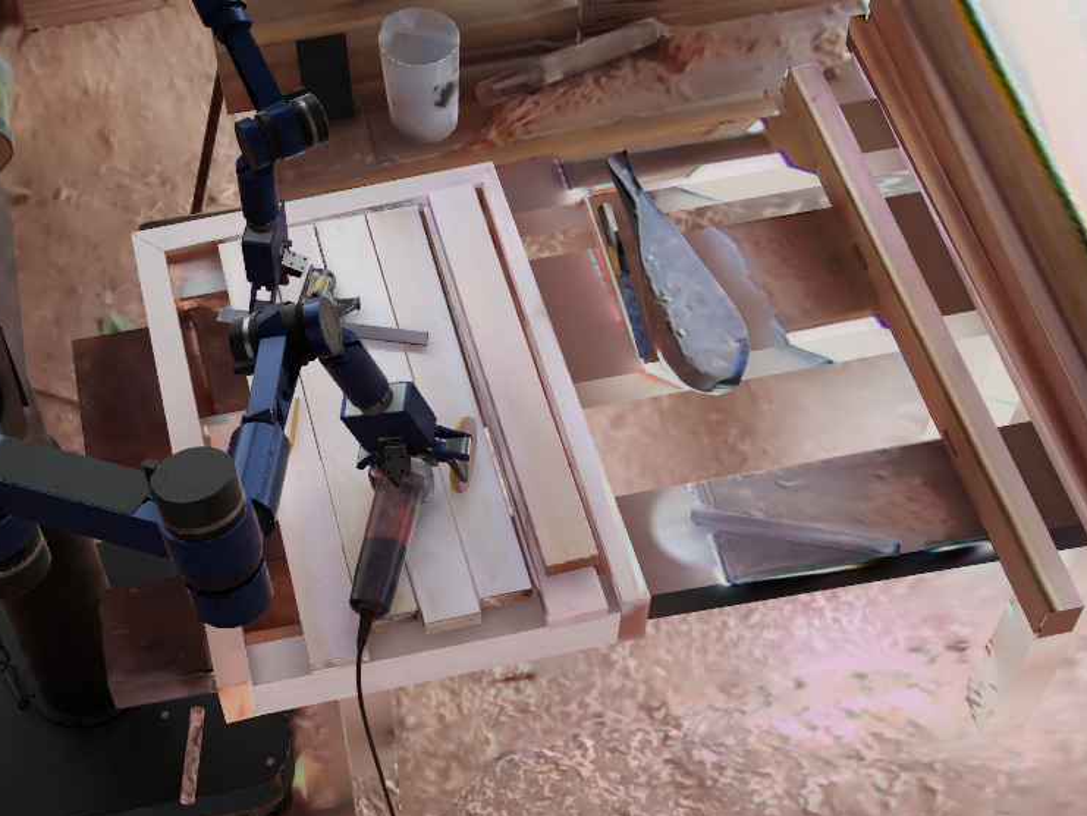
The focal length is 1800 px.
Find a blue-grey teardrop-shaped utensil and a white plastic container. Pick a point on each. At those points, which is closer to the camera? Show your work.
Blue-grey teardrop-shaped utensil: at (684, 291), depth ≈ 260.8 cm
White plastic container: at (426, 103), depth ≈ 288.6 cm
Depths: 260.8 < 288.6
Closer to the camera: blue-grey teardrop-shaped utensil
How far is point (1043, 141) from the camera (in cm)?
259.3
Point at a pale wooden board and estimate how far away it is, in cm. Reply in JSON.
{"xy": [470, 239], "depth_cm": 256.9}
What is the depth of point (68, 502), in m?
1.590
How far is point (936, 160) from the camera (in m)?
2.757
